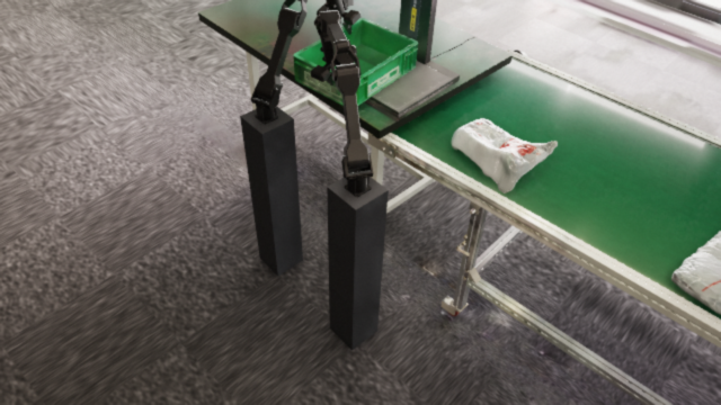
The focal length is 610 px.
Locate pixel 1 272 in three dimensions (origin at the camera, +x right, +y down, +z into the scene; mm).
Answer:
(-1576, 309, 2662)

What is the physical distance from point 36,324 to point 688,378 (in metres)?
2.638

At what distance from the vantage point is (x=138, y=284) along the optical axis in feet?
8.679

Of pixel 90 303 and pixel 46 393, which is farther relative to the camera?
pixel 90 303

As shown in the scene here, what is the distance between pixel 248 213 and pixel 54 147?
1.197 metres

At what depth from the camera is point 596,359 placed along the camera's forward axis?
6.951 feet

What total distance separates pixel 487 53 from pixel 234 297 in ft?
4.932

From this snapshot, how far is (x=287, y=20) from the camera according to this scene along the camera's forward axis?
2091 millimetres

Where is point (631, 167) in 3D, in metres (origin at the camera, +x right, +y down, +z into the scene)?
(0.978, -0.128, 2.189)

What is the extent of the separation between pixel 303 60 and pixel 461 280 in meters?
1.046

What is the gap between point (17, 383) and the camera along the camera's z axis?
2292mm

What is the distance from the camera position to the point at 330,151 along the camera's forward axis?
3.345 metres

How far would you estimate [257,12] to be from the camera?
2.787m

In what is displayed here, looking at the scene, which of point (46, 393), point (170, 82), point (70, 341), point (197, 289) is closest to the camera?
point (46, 393)

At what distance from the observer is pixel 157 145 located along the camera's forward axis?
10.912 ft

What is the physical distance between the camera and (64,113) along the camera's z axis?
350.7 centimetres

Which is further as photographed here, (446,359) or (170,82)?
(170,82)
